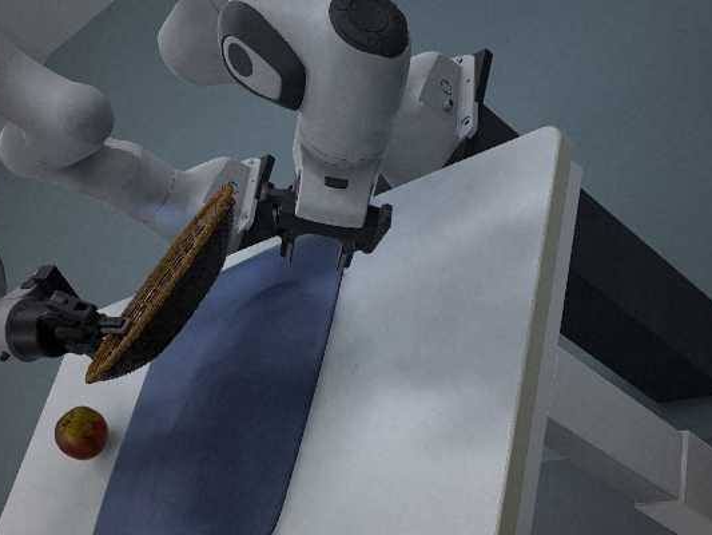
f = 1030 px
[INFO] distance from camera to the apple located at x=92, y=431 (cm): 151.8
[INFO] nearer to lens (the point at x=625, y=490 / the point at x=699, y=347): point at x=625, y=490
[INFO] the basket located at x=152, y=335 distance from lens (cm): 111.2
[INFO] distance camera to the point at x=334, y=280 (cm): 129.8
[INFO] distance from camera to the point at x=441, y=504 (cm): 97.4
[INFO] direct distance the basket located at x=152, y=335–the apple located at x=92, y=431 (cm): 47.1
